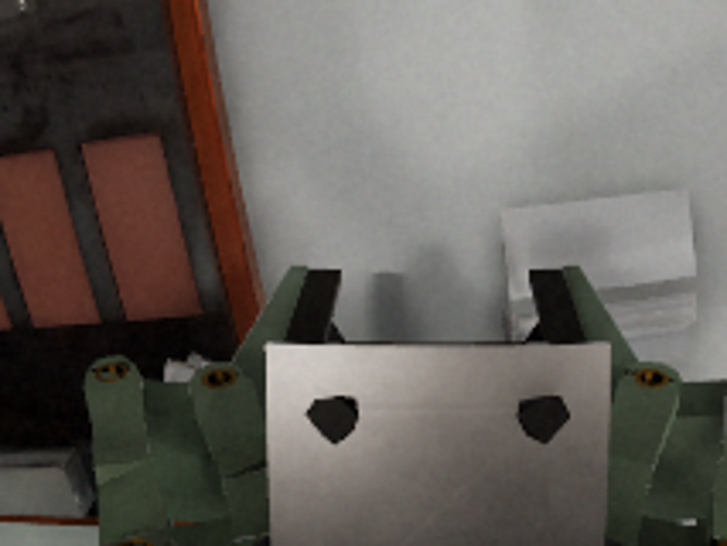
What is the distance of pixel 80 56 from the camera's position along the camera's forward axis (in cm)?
27.4

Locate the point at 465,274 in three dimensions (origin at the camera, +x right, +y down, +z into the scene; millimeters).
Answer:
(41, 1, 316)

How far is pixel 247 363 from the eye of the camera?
0.14 metres

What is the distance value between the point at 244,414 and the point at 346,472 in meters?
0.06

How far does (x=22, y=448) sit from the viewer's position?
0.35m

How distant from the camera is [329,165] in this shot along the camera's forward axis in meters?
0.30

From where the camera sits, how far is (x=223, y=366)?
133 millimetres

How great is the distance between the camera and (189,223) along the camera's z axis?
11.75 inches

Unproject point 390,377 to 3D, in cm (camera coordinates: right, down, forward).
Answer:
(0.2, 0.8, 6.2)

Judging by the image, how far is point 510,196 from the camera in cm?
30.1

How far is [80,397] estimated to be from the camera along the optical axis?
338 millimetres

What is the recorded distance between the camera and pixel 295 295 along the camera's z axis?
6.65 inches

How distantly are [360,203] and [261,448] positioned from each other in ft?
0.66

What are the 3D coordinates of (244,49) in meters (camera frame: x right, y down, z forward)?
(-0.045, -0.082, 0.285)
